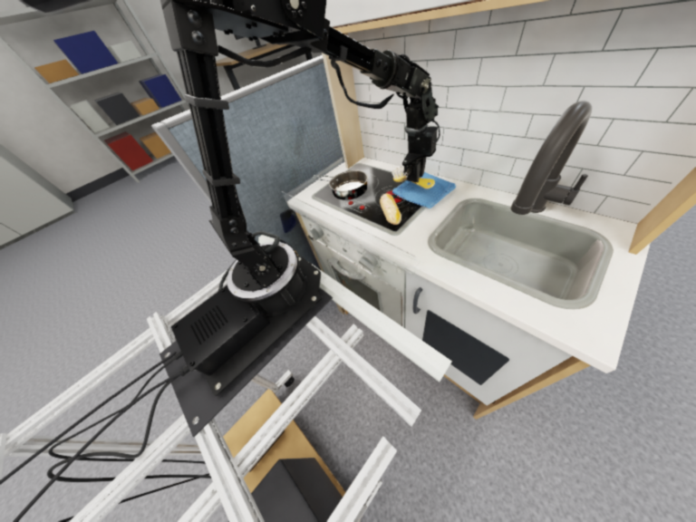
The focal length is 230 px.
From where the picture was taken, point (455, 508) is about 633 millimetres away.
The actual distance between the bread at (385, 202) and the silver pot at (349, 187) is close to 157 millimetres.
In this photo, of the bread at (385, 202) and point (459, 392), the one closer to the camera is the bread at (385, 202).
In camera coordinates, point (349, 319) has a depth of 1060 millimetres.
